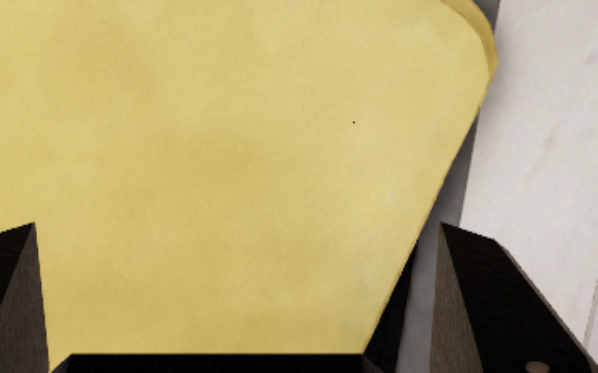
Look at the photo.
The distance between the camera and the surface at (x=373, y=325) comes out to 26 cm.
Compared with the surface at (x=24, y=283), the surface at (x=19, y=55) is farther from the lens by 7 cm.
The surface at (x=219, y=192) has a depth from the camera of 25 cm.
The camera sees the surface at (x=302, y=270) at a depth of 25 cm.
The surface at (x=180, y=273) has a depth from the camera of 25 cm.
From where the picture was taken, the surface at (x=137, y=223) is about 25 cm away.
Measured point to point, the surface at (x=219, y=192) and the surface at (x=19, y=55) are 5 cm apart.
